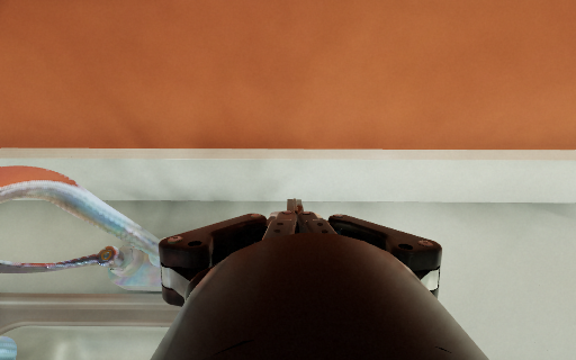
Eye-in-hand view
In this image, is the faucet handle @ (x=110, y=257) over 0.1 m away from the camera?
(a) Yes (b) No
a
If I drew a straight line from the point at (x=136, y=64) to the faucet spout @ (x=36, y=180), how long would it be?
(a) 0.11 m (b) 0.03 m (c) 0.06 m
a
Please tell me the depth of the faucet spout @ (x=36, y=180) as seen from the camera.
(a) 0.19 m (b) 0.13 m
b
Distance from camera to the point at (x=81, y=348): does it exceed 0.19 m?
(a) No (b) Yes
b
